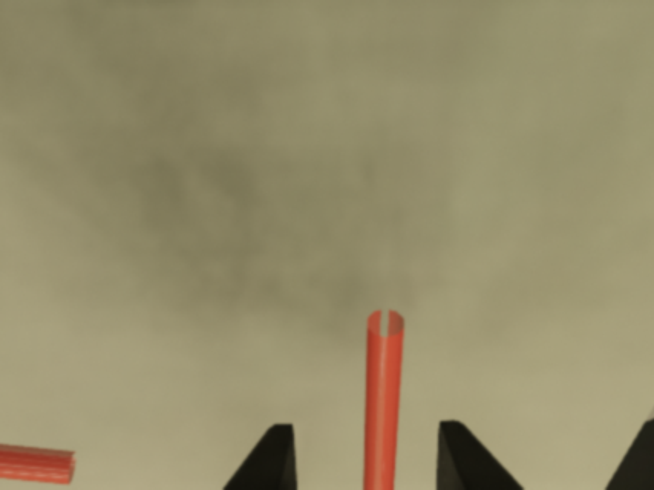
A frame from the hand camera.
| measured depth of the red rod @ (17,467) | 5.5 inches |
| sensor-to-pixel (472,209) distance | 4.2 inches |
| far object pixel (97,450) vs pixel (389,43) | Pixel (97,450) |
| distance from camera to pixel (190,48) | 3.7 inches |
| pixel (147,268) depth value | 4.6 inches |
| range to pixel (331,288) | 4.6 inches |
